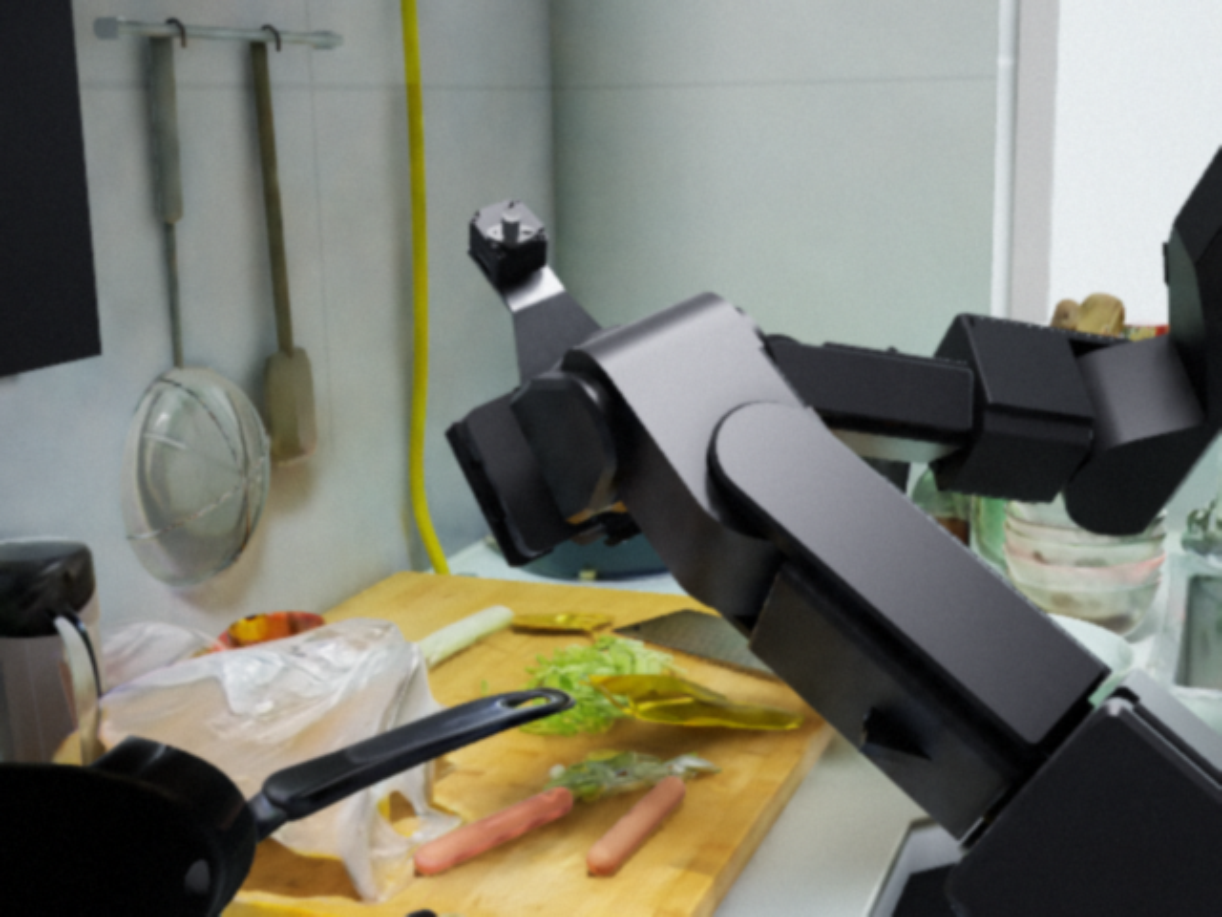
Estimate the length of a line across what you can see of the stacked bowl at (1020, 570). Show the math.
True size ≈ 12.8 cm
Opposite edges: (1008, 565), (1158, 569)
Size in pixels = √((1158 - 1008)² + (569 - 565)²) = 150 px
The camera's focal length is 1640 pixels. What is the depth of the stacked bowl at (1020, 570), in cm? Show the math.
Distance = focal length · true size / size in pixels = 1640 · 12.8 / 150 = 139.9 cm
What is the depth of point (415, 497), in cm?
167.6
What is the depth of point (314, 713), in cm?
105.2
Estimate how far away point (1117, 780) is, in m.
0.482
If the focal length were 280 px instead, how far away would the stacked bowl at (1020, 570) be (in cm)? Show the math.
Distance = focal length · true size / size in pixels = 280 · 12.8 / 150 = 23.9 cm
